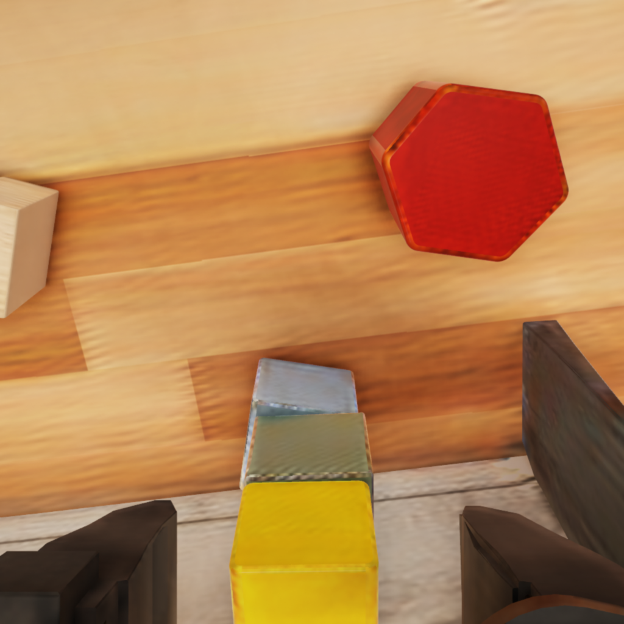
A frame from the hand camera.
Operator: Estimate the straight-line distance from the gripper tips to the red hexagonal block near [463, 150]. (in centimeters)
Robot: Roughly 9.1 centimeters.
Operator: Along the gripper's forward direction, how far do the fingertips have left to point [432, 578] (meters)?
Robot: Approximately 0.048 meters.
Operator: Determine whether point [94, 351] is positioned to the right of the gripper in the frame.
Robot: No.
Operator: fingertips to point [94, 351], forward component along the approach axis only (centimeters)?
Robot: I'd say 8.2 centimeters.
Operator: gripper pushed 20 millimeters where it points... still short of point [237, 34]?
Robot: Yes.
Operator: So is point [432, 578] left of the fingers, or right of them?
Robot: Right, as far as I can tell.
